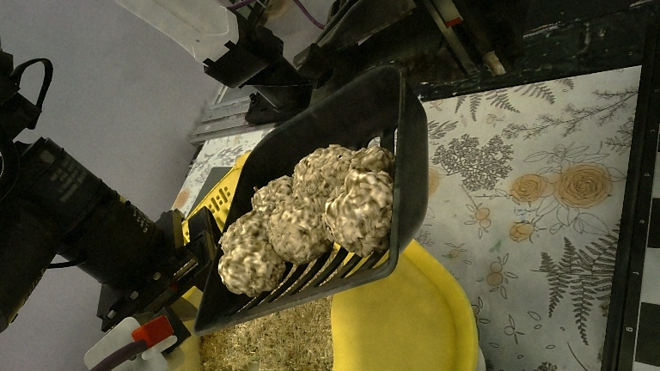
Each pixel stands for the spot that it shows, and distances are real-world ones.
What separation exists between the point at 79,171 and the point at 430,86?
375 millimetres

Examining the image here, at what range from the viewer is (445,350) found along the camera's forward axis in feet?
0.837

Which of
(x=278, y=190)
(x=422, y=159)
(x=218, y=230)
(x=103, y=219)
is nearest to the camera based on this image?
(x=422, y=159)

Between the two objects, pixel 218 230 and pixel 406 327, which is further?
pixel 218 230

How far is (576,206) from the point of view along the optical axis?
0.349 m

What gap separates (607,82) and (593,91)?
0.041 ft

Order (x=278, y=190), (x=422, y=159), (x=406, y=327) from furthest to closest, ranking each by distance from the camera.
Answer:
(x=406, y=327) > (x=278, y=190) > (x=422, y=159)

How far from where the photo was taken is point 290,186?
0.703 ft

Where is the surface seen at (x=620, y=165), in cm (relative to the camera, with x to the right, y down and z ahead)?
(21.9, -1.5, 34.4)

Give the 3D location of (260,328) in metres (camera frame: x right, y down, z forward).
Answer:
(-0.073, 0.150, 0.478)

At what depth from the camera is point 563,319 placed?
12.40 inches

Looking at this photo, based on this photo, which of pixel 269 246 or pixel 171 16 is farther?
pixel 171 16

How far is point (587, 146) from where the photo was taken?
1.206 feet

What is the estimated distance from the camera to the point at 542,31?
46.2 centimetres

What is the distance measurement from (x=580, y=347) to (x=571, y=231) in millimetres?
85

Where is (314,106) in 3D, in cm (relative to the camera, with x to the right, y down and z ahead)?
(-0.8, -3.9, 22.5)

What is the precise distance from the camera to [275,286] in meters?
0.181

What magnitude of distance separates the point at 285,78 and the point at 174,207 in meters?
0.305

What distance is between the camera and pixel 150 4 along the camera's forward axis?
0.491 meters

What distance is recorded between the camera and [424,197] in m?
0.163

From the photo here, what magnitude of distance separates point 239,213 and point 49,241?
5.33 inches

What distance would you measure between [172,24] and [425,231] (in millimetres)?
363

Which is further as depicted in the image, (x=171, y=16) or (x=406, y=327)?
(x=171, y=16)
